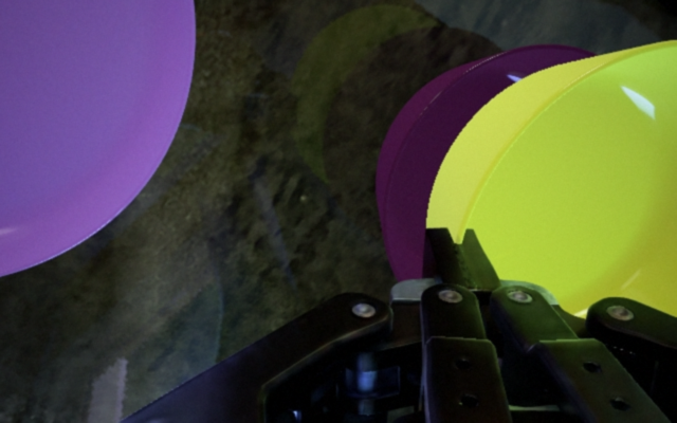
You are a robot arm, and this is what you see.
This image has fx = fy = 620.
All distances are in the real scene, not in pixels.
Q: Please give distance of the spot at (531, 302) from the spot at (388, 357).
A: 3 cm
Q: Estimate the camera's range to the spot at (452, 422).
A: 9 cm
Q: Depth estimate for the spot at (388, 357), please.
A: 12 cm
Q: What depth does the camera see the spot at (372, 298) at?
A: 13 cm
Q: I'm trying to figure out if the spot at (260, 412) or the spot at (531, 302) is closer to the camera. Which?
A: The spot at (260, 412)
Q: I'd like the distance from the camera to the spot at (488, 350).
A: 10 cm
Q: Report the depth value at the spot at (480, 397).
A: 9 cm
